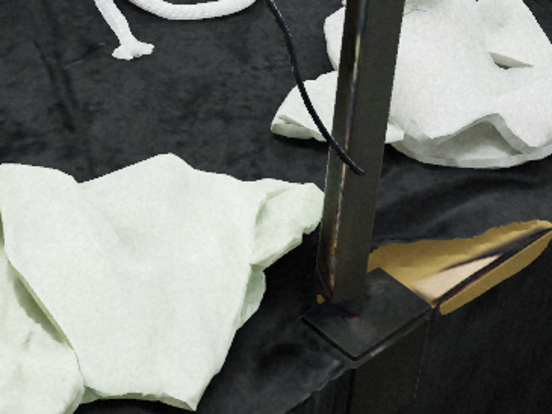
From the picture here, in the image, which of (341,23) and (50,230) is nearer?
(50,230)

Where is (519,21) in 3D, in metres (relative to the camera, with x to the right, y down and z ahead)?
(0.173, -0.132, 1.114)

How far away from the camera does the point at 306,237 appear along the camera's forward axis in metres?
0.949

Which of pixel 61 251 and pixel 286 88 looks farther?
pixel 286 88

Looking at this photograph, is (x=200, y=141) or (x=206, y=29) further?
(x=206, y=29)

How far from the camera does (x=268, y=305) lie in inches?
35.80

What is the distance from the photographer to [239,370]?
0.869 m

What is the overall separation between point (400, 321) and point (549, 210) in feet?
0.495

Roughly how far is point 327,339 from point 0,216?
0.202 meters

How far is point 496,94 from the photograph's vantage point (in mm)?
1056

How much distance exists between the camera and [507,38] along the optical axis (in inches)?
43.34

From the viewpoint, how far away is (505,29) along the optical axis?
43.77 inches

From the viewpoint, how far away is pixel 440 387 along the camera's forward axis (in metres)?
0.981

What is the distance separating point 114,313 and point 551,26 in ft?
1.514

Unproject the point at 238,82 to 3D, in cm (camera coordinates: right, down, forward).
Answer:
(-2.6, -8.6, 106.6)

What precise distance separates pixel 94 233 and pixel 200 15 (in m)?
0.305

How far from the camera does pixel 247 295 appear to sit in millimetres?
901
